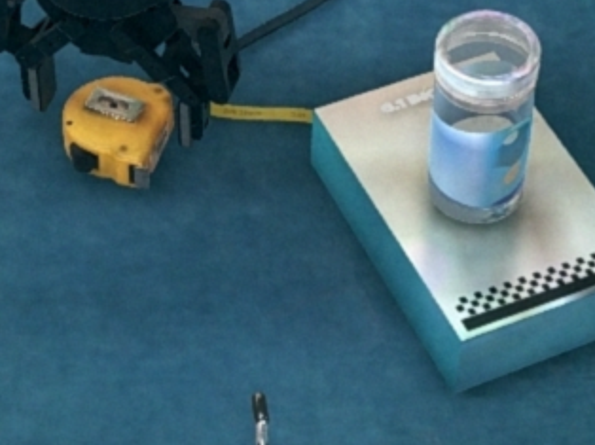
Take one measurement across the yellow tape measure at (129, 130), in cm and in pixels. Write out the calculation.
Real size ≈ 6.4 cm
Opposite edges: (62, 110), (166, 142)
Apparent size = sqrt((166 - 62)^2 + (142 - 110)^2) = 109 px
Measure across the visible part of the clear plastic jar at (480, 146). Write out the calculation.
Real size ≈ 5.3 cm
Opposite edges: (430, 140), (528, 152)
Apparent size = sqrt((528 - 430)^2 + (152 - 140)^2) = 99 px
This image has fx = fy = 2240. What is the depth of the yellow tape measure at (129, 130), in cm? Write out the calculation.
Distance from the camera = focal length * real size / apparent size = 2240 * 6.4 / 109 = 131.5 cm
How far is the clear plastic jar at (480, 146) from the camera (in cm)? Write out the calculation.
Distance from the camera = focal length * real size / apparent size = 2240 * 5.3 / 99 = 119.9 cm
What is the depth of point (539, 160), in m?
1.270
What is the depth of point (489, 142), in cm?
118.7
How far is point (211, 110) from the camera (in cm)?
135.2
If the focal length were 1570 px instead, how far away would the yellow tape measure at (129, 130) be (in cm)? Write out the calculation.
Distance from the camera = focal length * real size / apparent size = 1570 * 6.4 / 109 = 92.2 cm
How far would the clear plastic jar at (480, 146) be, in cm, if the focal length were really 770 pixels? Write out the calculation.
Distance from the camera = focal length * real size / apparent size = 770 * 5.3 / 99 = 41.2 cm
